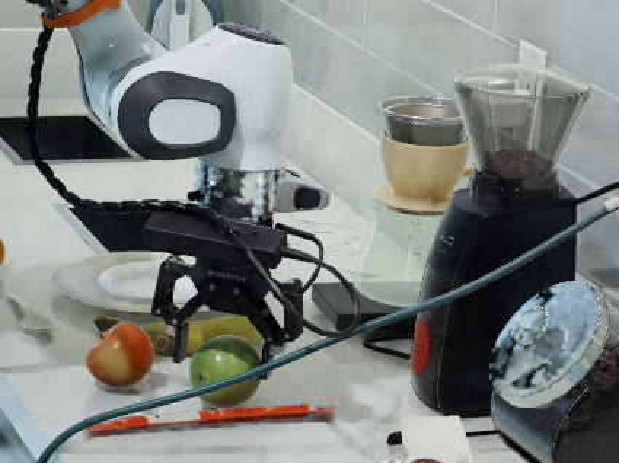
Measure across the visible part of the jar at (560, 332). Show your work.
Real size ≈ 12.9 cm
Endpoints: (499, 394), (599, 294)
Apparent size = √((599 − 499)² + (394 − 294)²) = 141 px
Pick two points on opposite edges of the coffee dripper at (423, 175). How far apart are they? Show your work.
Real size ≈ 7.4 cm
Endpoints: (421, 212), (426, 145)
Apparent size = √((426 − 421)² + (212 − 145)²) = 67 px
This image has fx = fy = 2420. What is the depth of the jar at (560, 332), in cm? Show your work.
Depth = focal length × real size ÷ apparent size = 2420 × 12.9 ÷ 141 = 221.4 cm
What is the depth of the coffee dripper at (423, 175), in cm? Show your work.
Depth = focal length × real size ÷ apparent size = 2420 × 7.4 ÷ 67 = 267.3 cm
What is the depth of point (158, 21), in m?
3.54
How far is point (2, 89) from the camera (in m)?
3.61
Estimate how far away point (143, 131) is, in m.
2.26
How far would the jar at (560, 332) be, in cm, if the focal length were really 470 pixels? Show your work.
Depth = focal length × real size ÷ apparent size = 470 × 12.9 ÷ 141 = 43.0 cm
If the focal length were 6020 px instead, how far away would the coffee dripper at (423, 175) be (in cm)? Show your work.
Depth = focal length × real size ÷ apparent size = 6020 × 7.4 ÷ 67 = 664.9 cm
